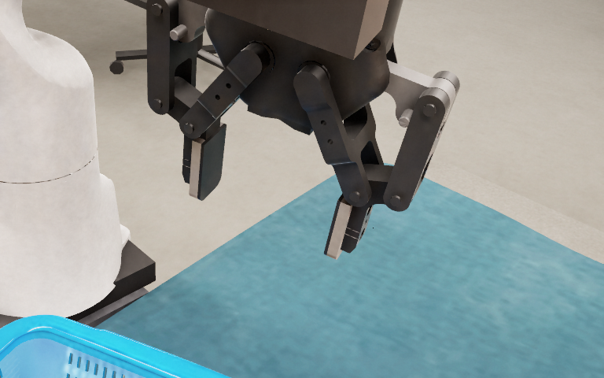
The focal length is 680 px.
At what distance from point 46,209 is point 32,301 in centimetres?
9.4

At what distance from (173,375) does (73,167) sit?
20.1 centimetres

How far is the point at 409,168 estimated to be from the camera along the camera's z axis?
283 millimetres

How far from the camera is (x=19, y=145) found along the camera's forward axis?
53.0cm

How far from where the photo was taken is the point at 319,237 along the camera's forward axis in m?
0.794

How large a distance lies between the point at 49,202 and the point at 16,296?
0.327 ft

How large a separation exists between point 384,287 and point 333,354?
0.390ft

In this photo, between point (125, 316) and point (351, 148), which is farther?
point (125, 316)

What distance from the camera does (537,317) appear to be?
0.721 metres

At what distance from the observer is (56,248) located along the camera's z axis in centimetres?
59.2

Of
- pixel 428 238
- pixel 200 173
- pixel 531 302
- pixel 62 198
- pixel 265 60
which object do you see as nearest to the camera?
pixel 265 60

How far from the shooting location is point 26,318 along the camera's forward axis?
506mm

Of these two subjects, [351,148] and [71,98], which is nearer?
[351,148]

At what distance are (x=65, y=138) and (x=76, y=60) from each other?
0.064 metres

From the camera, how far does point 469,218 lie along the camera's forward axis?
862 mm

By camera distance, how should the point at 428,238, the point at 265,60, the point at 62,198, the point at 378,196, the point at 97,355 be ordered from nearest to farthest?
the point at 265,60 < the point at 378,196 < the point at 97,355 < the point at 62,198 < the point at 428,238

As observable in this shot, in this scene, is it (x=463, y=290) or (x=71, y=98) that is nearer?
(x=71, y=98)

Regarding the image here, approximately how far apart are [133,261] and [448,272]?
0.346 m

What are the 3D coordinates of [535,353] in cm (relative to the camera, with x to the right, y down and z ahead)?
(23.3, 16.4, 67.7)

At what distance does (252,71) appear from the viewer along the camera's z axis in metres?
0.280

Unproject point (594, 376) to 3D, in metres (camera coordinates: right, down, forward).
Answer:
(0.284, 0.182, 0.660)

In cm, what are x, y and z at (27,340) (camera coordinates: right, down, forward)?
(-20.2, 11.1, 49.9)

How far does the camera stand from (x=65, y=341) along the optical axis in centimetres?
49.9
